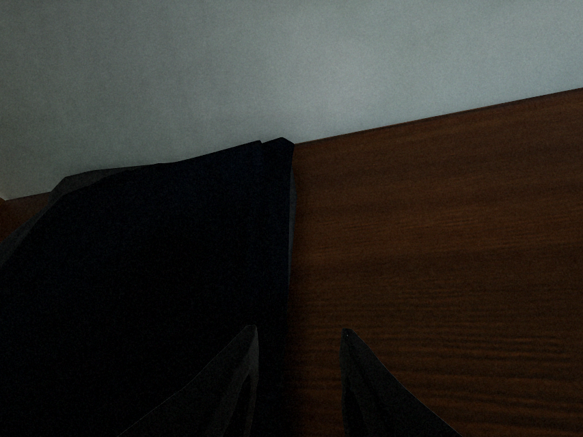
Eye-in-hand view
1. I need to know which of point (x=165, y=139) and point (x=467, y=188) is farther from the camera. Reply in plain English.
That would be point (x=165, y=139).
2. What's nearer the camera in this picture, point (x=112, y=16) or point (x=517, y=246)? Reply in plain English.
Looks like point (x=517, y=246).
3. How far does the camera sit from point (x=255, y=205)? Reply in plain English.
Around 20.9 cm.
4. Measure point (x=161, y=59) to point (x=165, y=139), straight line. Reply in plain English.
Straight line: 8.5 cm.
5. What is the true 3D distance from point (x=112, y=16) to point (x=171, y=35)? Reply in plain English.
4.4 cm
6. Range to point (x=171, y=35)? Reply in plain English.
The depth is 21.5 cm.
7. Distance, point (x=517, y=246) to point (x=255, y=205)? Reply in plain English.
I'd say 17.0 cm.
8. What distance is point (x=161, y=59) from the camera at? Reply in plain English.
23.0 cm, roughly.
